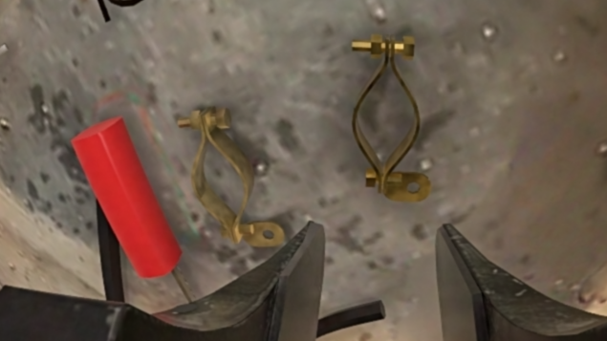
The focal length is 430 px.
how far the brass clamp @ <212, 124> from gripper fingers
(A) 8.3 centimetres
(B) 4.6 centimetres
-> A
How long is a straight line from the fingertips to the red handled screwdriver @ <95, 145>?
(A) 12.4 centimetres
(B) 3.7 centimetres
(C) 8.3 centimetres
(D) 5.5 centimetres
-> A
